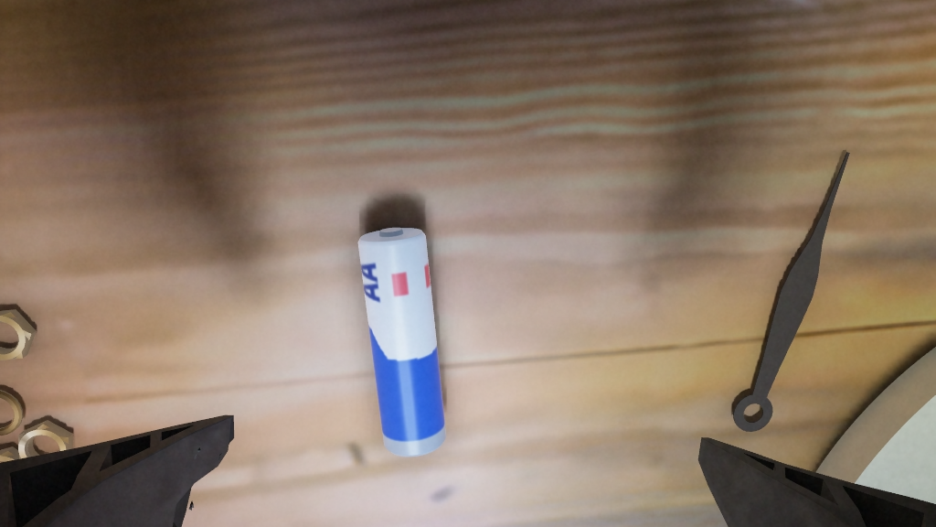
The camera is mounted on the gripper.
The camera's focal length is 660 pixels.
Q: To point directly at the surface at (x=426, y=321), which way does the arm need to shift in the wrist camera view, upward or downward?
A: Up from the camera's view.
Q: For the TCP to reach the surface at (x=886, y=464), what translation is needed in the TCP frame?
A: 4.0 inches to the right, 1.1 inches down and 1.6 inches forward from the fingertips.
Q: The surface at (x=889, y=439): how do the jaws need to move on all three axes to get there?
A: 4.0 inches to the right, 0.8 inches down and 1.5 inches forward, relative to the hand.
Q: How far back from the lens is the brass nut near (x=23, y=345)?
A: Estimated at 5.6 inches.
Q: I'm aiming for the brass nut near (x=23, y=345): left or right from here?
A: Left, I think.
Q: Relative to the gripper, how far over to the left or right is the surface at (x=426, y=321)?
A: Looks like 0.4 inches to the left.
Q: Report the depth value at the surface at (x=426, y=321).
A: Close to 5.5 inches.
